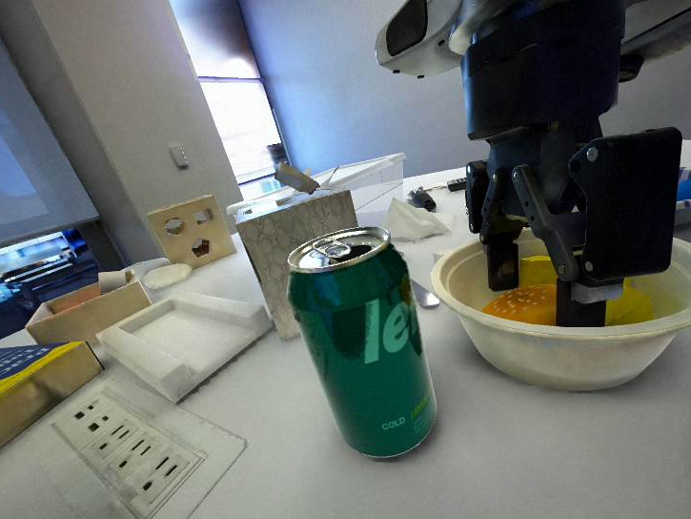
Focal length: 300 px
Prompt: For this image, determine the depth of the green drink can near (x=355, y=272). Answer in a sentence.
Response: The green drink can near (x=355, y=272) is at a depth of 12.8 cm.

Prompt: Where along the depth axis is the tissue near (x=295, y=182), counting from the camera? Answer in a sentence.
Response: Relative to the camera, the tissue near (x=295, y=182) sits at a depth of 29.8 cm.

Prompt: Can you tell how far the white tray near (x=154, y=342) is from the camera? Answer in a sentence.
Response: The white tray near (x=154, y=342) appears at a camera distance of 35.3 cm.

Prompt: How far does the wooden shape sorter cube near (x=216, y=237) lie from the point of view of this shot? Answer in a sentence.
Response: The camera's distance to the wooden shape sorter cube near (x=216, y=237) comes out to 68.1 cm.

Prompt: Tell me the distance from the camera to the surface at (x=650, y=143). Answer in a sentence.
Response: Judging by eye, the surface at (x=650, y=143) is 11.1 cm from the camera.

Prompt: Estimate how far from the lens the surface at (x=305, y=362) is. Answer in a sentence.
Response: The distance from the camera to the surface at (x=305, y=362) is 26.7 cm.

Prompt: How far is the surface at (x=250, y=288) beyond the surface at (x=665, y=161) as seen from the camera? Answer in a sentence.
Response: The depth gap between the surface at (x=665, y=161) and the farther surface at (x=250, y=288) is 35.8 cm.

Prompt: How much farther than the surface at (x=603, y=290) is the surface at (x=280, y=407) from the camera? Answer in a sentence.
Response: Measured from the camera, the surface at (x=280, y=407) sits behind the surface at (x=603, y=290) by 8.4 cm.

